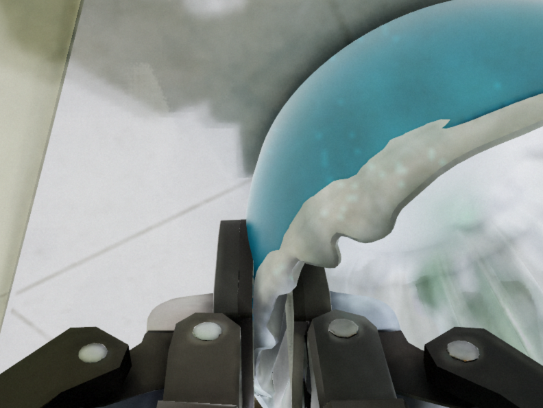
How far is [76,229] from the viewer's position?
197 mm

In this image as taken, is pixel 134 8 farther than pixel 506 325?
No

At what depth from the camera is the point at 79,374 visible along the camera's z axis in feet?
0.41

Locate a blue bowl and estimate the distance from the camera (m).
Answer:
[317, 135], 0.150 m

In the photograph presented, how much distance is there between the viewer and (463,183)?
0.668 feet

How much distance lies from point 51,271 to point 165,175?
4.2cm

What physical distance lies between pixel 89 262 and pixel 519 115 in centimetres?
12.1

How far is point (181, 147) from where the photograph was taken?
186mm

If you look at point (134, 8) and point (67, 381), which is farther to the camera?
point (134, 8)

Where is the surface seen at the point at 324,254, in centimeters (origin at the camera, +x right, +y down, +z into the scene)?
(0.9, 0.9, 13.7)

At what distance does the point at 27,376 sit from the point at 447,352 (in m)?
0.07

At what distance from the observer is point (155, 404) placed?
13.0 cm

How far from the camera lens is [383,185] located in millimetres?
130

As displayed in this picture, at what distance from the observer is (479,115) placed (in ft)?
0.42

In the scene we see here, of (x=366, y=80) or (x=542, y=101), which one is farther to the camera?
(x=366, y=80)

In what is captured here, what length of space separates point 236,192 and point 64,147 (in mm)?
45

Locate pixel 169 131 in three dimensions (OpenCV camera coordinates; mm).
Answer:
(-23, -16, 181)

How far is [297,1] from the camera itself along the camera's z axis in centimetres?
16.4
